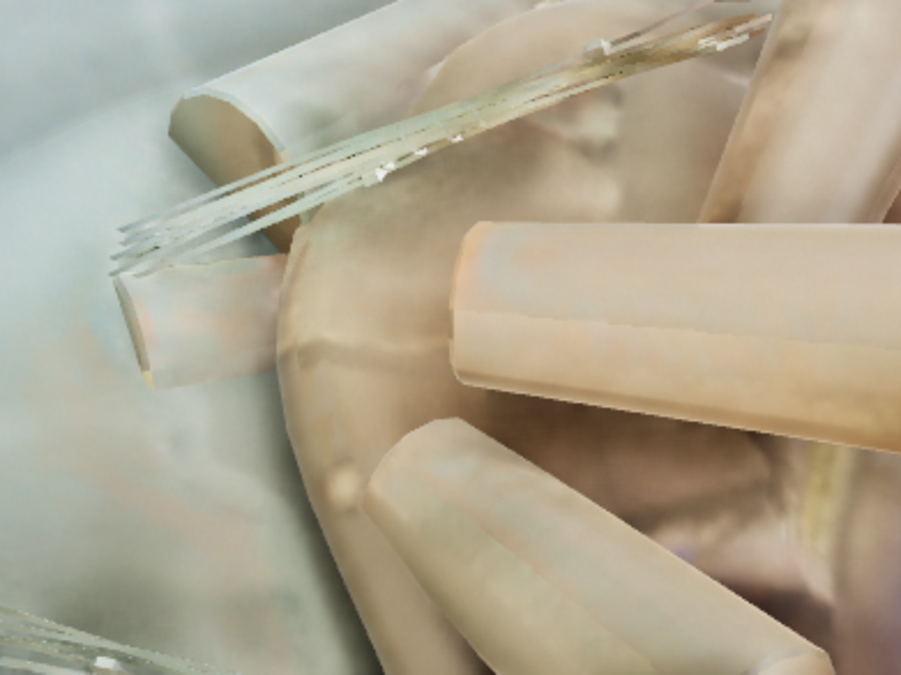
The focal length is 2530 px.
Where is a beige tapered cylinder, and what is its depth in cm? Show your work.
Position in the image: (883, 316)
Edges: (705, 423), (719, 223)
Size in the image = sqrt((719 - 705)^2 + (423 - 223)^2) = 200 px
Physical size ≈ 1.8 cm
Distance from the camera = focal length * physical size / size in the image = 2530 * 1.8 / 200 = 22.8 cm
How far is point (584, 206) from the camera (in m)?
0.270
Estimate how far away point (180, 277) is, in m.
0.265
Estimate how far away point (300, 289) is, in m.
0.261
